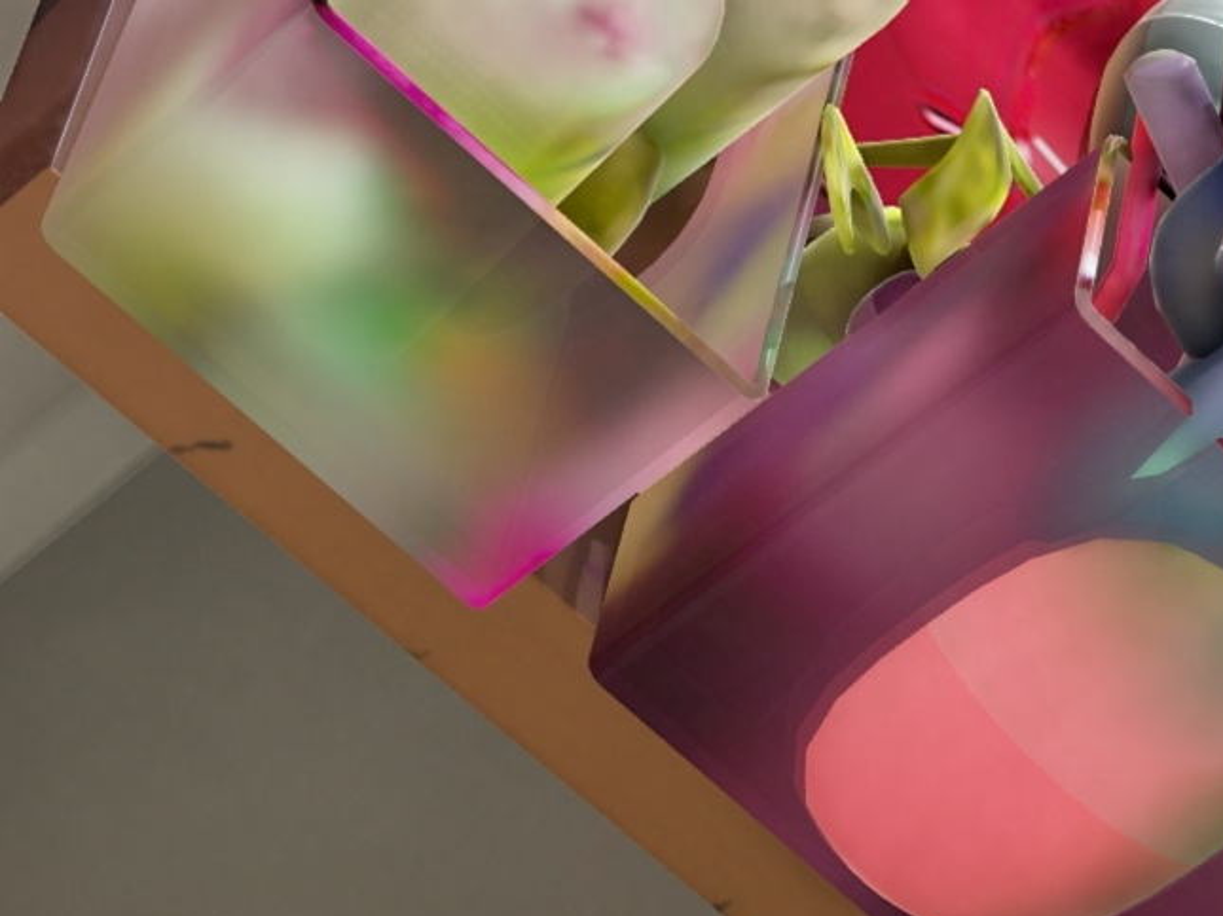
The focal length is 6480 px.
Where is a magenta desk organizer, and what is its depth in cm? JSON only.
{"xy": [983, 660], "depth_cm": 92.8}
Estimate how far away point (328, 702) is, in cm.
107.8
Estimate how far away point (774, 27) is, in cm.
93.4
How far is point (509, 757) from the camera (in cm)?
108.1
